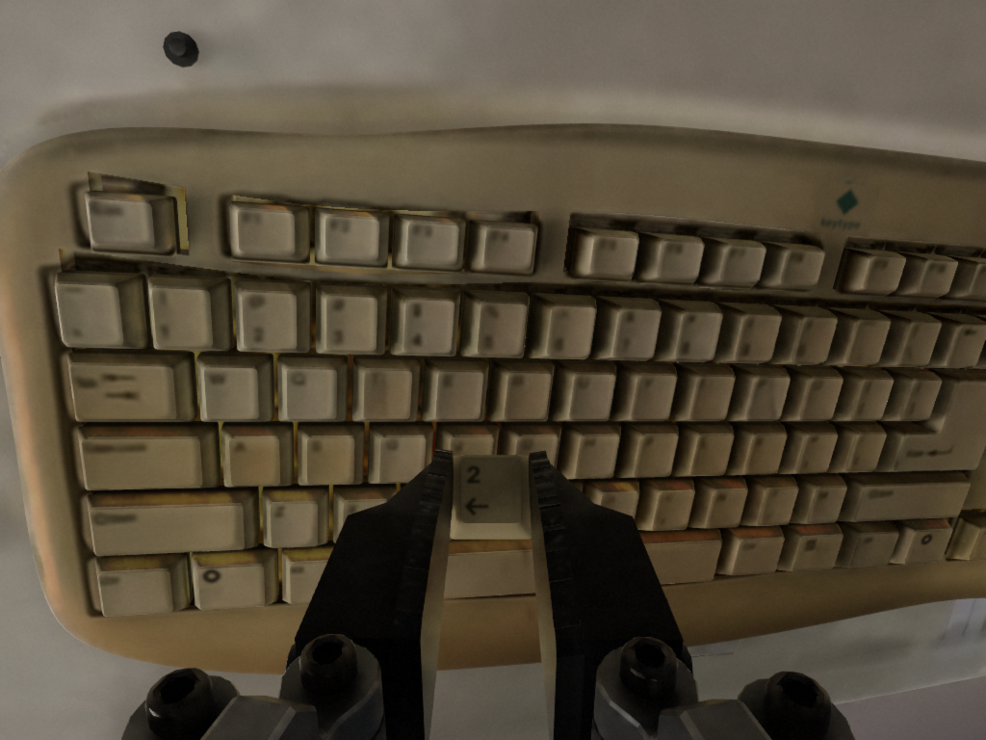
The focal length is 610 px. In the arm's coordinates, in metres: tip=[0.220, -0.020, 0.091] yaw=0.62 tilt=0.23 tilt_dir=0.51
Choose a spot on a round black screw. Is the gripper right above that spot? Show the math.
Round black screw: pixel (185, 46)
Spot straight below the gripper: (459, 404)
Error right in the picture ≈ -0.059 m
Error up in the picture ≈ 0.086 m
Picture right, in the arm's axes = (cos(yaw), sin(yaw)) = (cos(0.62), sin(0.62)) = (0.814, 0.581)
Picture up, in the arm's axes = (-sin(yaw), cos(yaw)) = (-0.581, 0.814)
Move = error right · picture right + error up · picture up = -0.059 · (0.814, 0.581) + 0.086 · (-0.581, 0.814) = (-0.098, 0.036) m
Target = tip + move = (0.220, -0.020) + (-0.098, 0.036) = (0.122, 0.016) m
Distance to move = √((-0.098)² + 0.036²) = 0.104 m
Lined up (within 0.02 m)? 0.104 ≥ 0.02, so no
